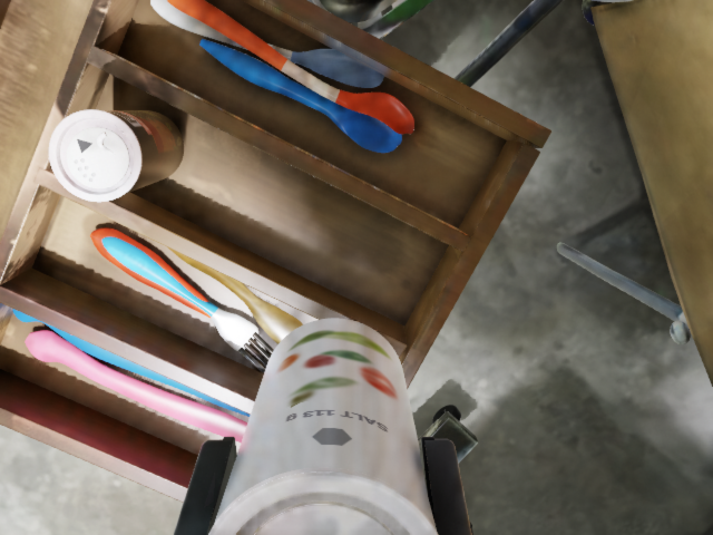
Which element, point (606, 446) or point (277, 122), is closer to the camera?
point (277, 122)

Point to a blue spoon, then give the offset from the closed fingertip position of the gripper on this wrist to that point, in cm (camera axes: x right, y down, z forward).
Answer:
(256, 69), offset (-5.0, -15.4, 23.0)

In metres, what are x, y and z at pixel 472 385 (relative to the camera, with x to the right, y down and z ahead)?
(0.208, 0.210, 1.198)

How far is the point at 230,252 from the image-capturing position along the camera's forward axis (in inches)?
15.07

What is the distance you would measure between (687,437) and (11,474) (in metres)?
1.232

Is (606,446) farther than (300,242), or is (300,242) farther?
(606,446)

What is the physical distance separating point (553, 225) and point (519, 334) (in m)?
0.199

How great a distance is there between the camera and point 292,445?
120mm

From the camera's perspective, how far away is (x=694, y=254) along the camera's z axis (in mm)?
639

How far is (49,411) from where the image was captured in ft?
1.325

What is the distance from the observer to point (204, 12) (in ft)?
1.193

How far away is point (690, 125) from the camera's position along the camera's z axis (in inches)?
21.64

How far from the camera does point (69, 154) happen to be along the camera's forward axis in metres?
0.309

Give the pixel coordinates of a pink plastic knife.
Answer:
(50, 348)

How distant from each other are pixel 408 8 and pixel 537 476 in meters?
0.878

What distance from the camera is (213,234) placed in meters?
0.402

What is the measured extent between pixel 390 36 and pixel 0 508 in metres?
1.064

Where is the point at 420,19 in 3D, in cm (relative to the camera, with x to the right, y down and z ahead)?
(9.9, -38.4, 104.0)

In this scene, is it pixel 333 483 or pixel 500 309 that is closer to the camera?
pixel 333 483
